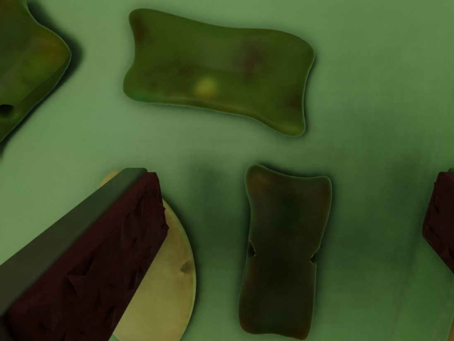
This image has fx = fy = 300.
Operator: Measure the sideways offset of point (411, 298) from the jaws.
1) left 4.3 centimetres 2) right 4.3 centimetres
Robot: 2)
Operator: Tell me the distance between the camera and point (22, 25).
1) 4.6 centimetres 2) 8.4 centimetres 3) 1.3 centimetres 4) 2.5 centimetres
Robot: 2)
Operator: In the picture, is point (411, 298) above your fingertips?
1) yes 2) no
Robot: 2)
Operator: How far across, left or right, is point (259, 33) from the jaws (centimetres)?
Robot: Left 0.9 centimetres.
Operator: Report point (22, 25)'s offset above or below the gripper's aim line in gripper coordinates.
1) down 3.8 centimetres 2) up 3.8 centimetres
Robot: 2)
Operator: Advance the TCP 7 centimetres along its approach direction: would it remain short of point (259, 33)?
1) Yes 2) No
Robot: 2)
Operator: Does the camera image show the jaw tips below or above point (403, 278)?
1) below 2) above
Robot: 2)
